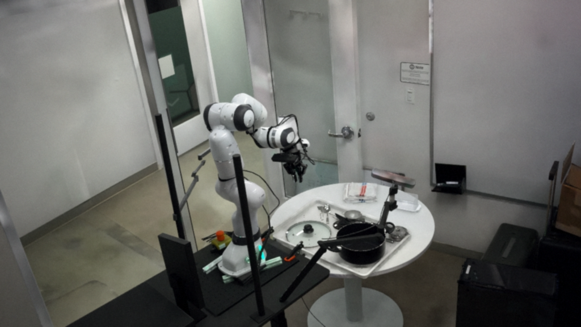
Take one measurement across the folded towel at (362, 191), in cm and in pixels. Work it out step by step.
Physical size ≈ 17.2 cm
Edges: (344, 191), (373, 191)
Apparent size = 373 − 344 = 29 px
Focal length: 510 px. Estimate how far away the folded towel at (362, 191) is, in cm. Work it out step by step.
Distance = focal length × physical size / apparent size = 510 × 17.2 / 29 = 302.5 cm
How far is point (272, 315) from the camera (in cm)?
201.8
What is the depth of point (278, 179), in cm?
397.3
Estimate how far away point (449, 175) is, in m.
3.374
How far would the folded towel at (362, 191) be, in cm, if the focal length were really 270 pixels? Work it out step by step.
Distance = focal length × physical size / apparent size = 270 × 17.2 / 29 = 160.1 cm
